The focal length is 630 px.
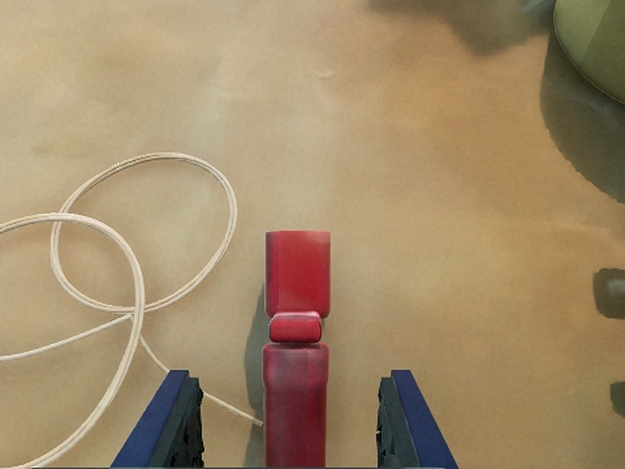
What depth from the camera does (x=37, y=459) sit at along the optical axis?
164 millimetres

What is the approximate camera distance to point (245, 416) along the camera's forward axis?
0.17m

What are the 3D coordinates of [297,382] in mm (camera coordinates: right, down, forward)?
(-3, 32, 136)

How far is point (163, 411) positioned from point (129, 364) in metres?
0.08

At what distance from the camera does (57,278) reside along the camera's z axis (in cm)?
19.2

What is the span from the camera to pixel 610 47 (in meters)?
0.22

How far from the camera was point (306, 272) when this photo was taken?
0.520 ft

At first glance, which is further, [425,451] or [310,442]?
[310,442]

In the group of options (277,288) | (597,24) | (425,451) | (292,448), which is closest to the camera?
(425,451)

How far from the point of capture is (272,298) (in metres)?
0.16

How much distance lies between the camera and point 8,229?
198mm

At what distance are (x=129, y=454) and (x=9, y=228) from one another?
0.429 ft

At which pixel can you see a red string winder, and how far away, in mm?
(294, 422), 136 mm

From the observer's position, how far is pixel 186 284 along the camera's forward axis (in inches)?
7.51

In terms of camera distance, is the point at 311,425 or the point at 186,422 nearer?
the point at 186,422

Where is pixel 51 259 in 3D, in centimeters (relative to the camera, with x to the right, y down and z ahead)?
(-8.1, 0.8, 19.5)

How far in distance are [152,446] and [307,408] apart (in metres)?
0.05

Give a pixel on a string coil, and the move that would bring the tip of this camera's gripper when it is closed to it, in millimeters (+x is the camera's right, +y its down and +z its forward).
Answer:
(185, 292), offset (-34, -22, 67)

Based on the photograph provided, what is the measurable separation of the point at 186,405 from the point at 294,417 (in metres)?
0.04
